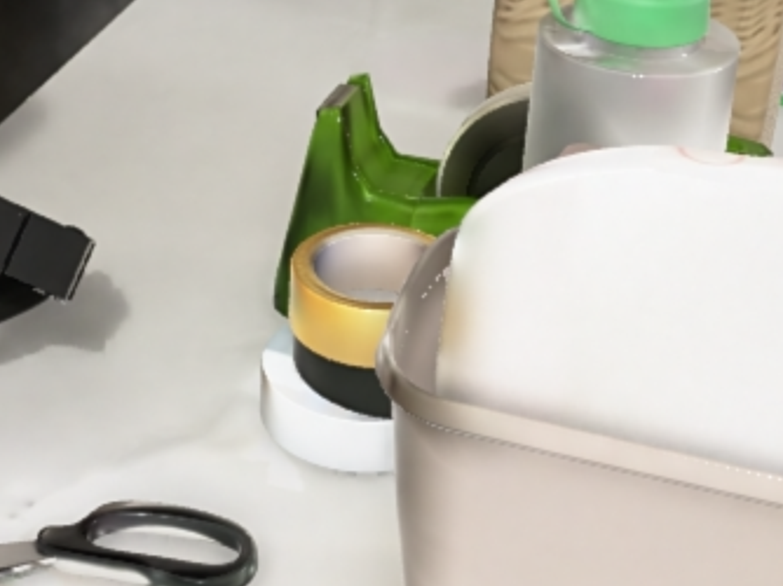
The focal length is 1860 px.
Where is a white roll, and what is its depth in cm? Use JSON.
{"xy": [310, 423], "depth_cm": 70.4}
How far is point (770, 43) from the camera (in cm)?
78.5
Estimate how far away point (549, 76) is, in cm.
63.3
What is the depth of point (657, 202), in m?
0.485
